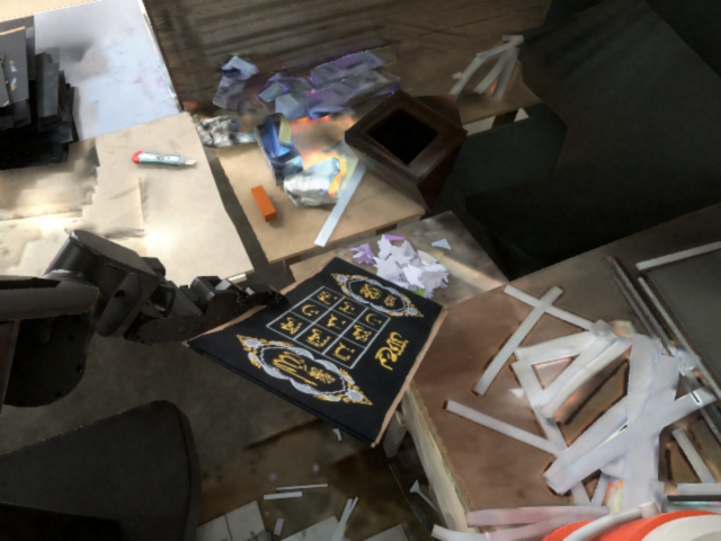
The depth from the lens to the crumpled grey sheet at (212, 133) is 1.4 metres.
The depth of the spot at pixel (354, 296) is 1.0 metres.
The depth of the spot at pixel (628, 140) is 1.5 metres.
